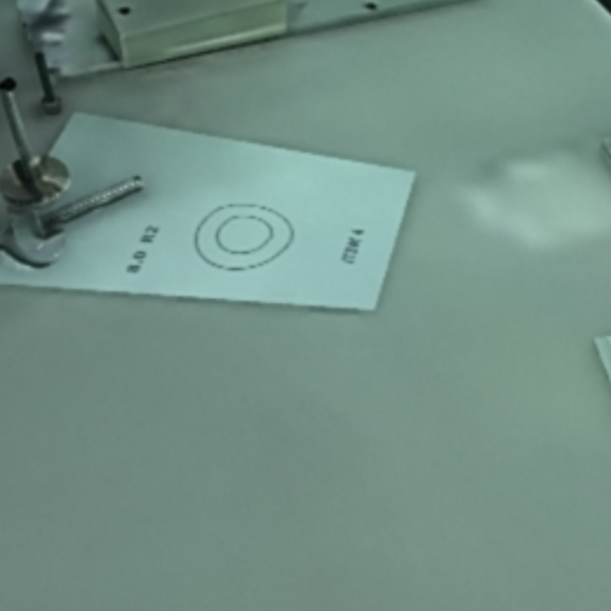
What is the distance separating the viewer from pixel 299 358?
1.293 feet

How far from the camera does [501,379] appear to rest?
39.1 centimetres

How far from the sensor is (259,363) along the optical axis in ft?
1.285

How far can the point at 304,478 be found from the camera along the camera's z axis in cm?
35.8

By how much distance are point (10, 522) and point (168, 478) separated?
66mm

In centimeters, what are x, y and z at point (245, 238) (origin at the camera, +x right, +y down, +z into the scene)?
(-3.2, -3.6, 43.4)

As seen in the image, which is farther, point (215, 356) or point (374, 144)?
point (374, 144)

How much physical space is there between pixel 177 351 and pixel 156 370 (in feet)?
0.046

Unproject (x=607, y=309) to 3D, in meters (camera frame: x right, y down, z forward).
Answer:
(0.155, 0.002, 0.419)

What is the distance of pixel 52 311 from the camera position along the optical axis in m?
0.405

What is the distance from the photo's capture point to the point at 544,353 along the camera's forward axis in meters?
0.401

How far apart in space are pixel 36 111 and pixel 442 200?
0.249m

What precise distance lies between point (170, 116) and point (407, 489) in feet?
0.886

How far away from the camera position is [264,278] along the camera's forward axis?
418mm

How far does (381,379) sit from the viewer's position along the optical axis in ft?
1.276
